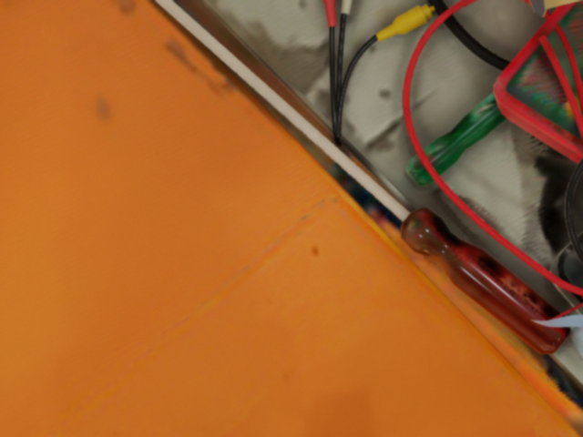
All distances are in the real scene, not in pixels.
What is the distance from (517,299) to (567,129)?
0.307 feet

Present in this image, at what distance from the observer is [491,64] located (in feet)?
2.84

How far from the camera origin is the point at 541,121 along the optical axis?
2.690 ft

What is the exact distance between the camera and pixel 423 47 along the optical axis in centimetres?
87.1

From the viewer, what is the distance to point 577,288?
0.81 metres

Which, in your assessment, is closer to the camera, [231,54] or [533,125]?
[533,125]

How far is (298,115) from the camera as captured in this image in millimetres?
874

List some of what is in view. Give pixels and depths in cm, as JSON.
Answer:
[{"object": "red handled screwdriver", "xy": [424, 229], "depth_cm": 85.1}, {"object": "pale blue flat ribbon", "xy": [575, 319], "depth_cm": 80.0}, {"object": "black cable", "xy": [474, 43], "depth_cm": 86.7}, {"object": "red multimeter", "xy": [538, 92], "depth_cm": 82.8}, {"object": "green rod", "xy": [446, 144], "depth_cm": 85.8}]

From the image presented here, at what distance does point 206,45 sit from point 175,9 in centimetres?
2.7

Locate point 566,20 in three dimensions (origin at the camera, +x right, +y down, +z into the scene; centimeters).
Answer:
(14.3, -10.3, 83.7)

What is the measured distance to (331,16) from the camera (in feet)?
2.89

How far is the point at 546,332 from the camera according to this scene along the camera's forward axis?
84.2 centimetres

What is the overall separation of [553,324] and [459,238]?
0.08 metres

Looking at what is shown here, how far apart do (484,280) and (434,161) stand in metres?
0.07

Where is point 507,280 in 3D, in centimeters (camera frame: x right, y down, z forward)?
(11.4, 3.3, 84.7)

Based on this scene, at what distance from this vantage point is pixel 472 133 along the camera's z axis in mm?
859
